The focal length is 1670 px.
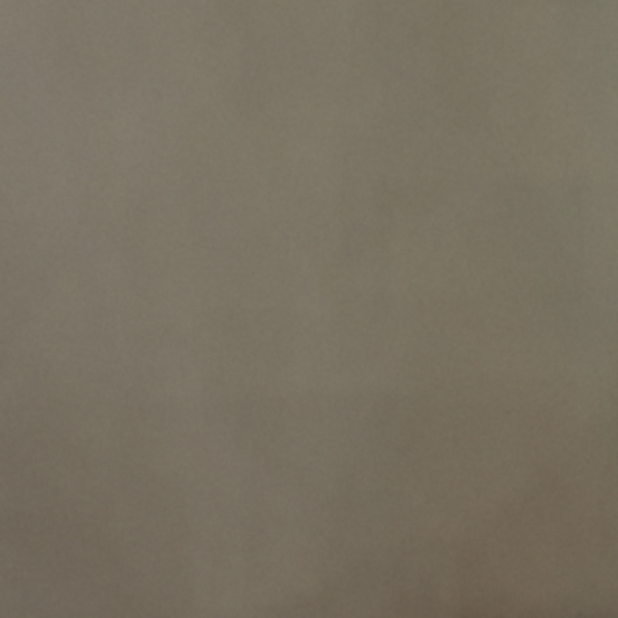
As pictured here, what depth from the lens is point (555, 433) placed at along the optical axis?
9.8 cm

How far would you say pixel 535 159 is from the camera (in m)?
0.095

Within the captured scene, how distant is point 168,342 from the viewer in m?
0.100

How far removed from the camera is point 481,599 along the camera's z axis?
0.101 meters

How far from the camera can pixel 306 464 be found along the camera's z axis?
0.100 m

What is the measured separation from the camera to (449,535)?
10.0 cm

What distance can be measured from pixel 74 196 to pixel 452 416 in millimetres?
25

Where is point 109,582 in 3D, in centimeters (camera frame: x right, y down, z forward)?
(-1.2, 1.7, 10.3)

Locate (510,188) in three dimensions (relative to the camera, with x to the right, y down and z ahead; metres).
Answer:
(0.012, -0.007, 0.096)

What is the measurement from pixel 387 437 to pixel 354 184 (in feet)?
0.050

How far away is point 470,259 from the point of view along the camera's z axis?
0.317 ft

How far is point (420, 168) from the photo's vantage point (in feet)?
0.315

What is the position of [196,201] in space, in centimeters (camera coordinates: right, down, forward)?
(-0.6, -0.6, 9.8)

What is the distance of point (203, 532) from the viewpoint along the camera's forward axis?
102 mm
